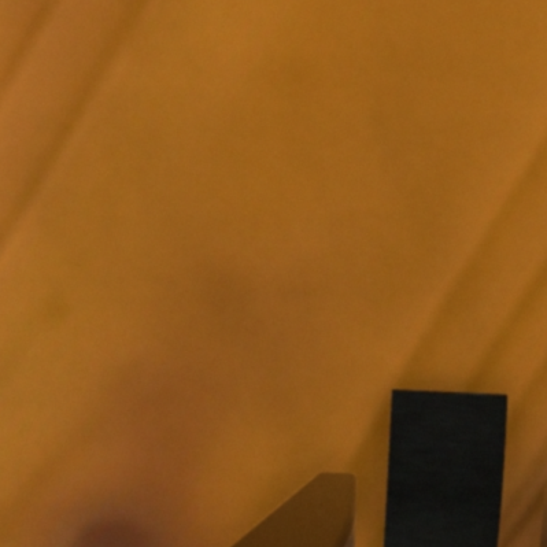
Question: In image space from the wrist cam, does the gripper go up or down toward the spot at (x=498, y=394)?
Answer: Up.

Question: how far left-right is the spot at (x=498, y=394) relative to the hand
Say it as you would aloud.
Answer: Six millimetres to the right.

